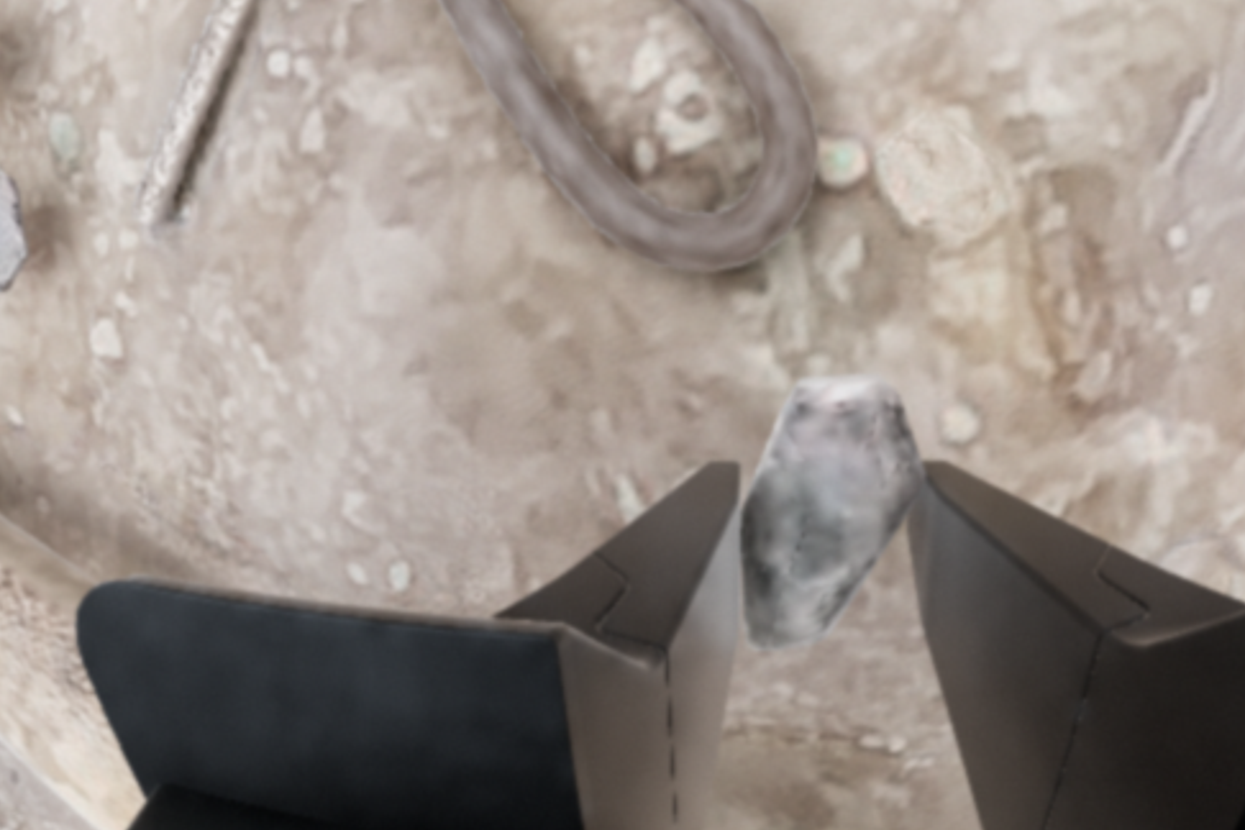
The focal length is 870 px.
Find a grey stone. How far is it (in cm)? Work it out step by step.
Position in the image: (849, 485)
Endpoints: (767, 650), (881, 378)
Apparent span = √((881 − 767)² + (650 − 378)²) = 295 px
Actual span ≈ 3.5 cm
Depth = focal length × actual span ÷ apparent span = 870 × 3.5 ÷ 295 = 10.3 cm
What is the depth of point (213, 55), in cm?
16.0
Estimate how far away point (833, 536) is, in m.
0.097
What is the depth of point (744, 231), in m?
0.153
